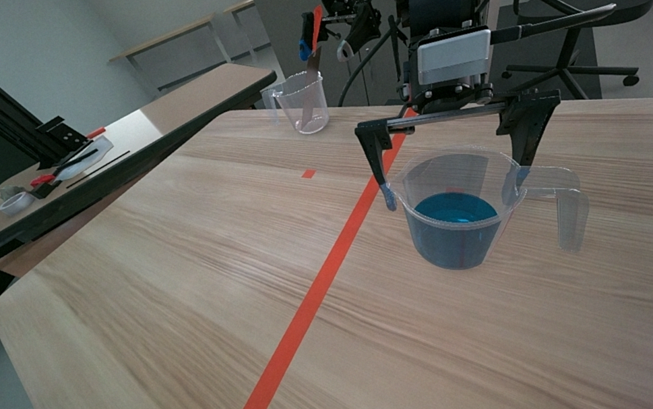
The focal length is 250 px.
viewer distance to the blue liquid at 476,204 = 24.0 cm
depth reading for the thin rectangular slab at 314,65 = 41.9 cm
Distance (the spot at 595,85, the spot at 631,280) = 188.7 cm
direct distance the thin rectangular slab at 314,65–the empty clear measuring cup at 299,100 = 5.9 cm
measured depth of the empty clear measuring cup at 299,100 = 43.8 cm
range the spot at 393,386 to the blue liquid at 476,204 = 17.5 cm
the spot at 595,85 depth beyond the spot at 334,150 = 95.4 cm
